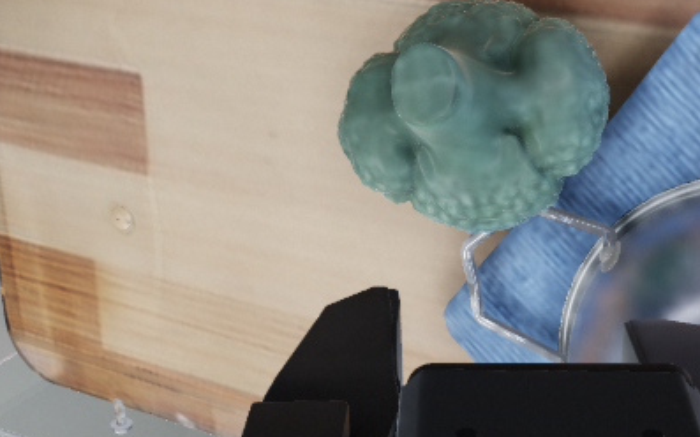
### In the actual world, the green toy vegetable at (484,111) is how far from the point at (420,127)? I need it in centimetres.
around 1.6 cm

### How far into the scene is the green toy vegetable at (484,111), counting from the camera? I need it in centimetres.
around 22.7 cm

### Which of these is closer to the viewer: the point at (554,244) or the point at (420,127)?
the point at (420,127)

### Is the point at (392,363) less than 6 cm away from where the picture was taken?
no

### Check whether the distance from the camera to the point at (573,289) exceeds 11 cm.
yes

### Depth estimate for the point at (618,279), please. I need it in centimetres.
around 23.9 cm

